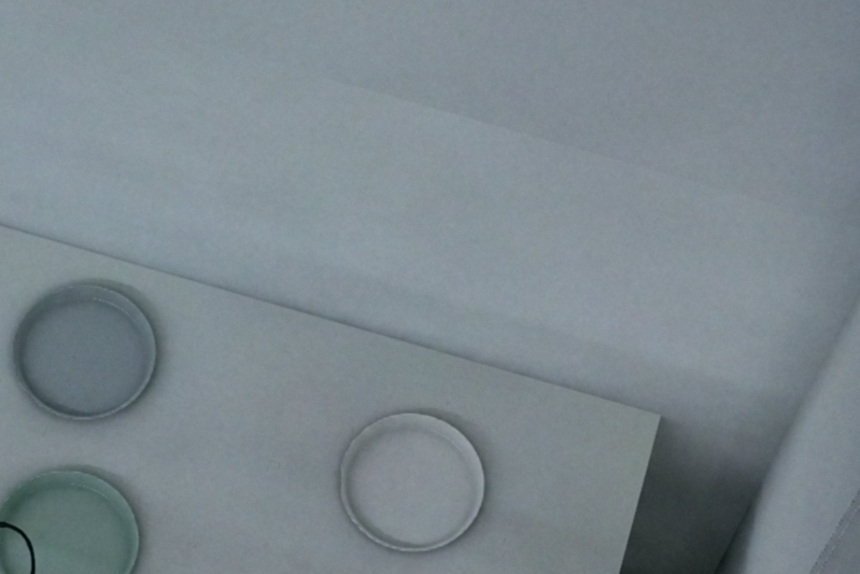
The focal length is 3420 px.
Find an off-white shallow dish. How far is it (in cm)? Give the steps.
Pixel: (383, 471)
Edge pixels: (361, 431), (462, 532)
Size in the image = √((462 − 361)² + (532 − 431)²) = 143 px
Physical size ≈ 18.3 cm
Depth = focal length × physical size / size in the image = 3420 × 18.3 / 143 = 437.7 cm
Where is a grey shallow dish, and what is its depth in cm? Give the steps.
Pixel: (75, 365)
Edge pixels: (11, 352), (155, 352)
Size in the image = 155 − 11 = 144 px
Physical size ≈ 18.5 cm
Depth = focal length × physical size / size in the image = 3420 × 18.5 / 144 = 439.4 cm
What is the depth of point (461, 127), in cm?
383.4
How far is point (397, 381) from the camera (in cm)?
442.7
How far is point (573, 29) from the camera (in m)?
3.55
